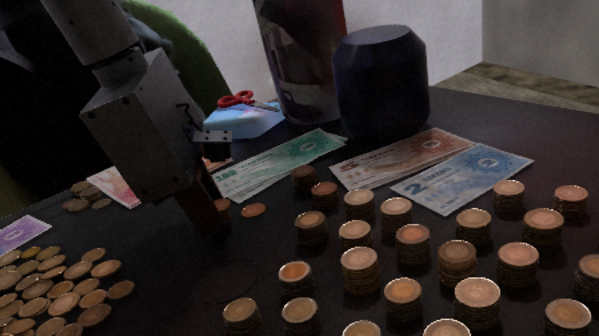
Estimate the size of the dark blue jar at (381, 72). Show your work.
Real size ≈ 14.1 cm
Edge pixels: (373, 26), (393, 143)
Size in pixels = √((393 − 373)² + (143 − 26)²) = 119 px
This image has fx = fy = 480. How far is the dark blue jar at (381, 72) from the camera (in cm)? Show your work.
Distance = focal length × real size ÷ size in pixels = 480 × 14.1 ÷ 119 = 56.9 cm
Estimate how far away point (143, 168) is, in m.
0.374
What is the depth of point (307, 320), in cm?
33.3
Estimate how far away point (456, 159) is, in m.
0.524
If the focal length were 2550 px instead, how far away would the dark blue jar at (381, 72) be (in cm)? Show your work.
Distance = focal length × real size ÷ size in pixels = 2550 × 14.1 ÷ 119 = 302.1 cm
